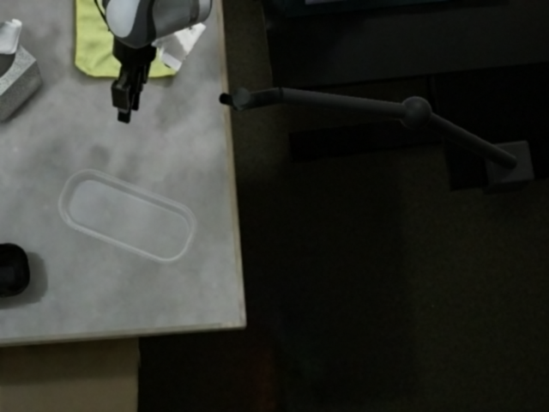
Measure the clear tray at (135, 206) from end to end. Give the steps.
Real size: about 25.4 cm
Edge pixels: (62, 190), (192, 242)
Size in the image = sqrt((192 - 62)^2 + (242 - 190)^2) = 140 px
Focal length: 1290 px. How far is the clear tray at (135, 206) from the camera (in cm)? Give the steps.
Distance = focal length * real size / size in the image = 1290 * 25.4 / 140 = 234.0 cm
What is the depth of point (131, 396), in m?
2.599
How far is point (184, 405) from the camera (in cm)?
304.9
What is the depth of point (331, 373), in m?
3.090
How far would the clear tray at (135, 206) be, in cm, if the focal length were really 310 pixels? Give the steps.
Distance = focal length * real size / size in the image = 310 * 25.4 / 140 = 56.2 cm
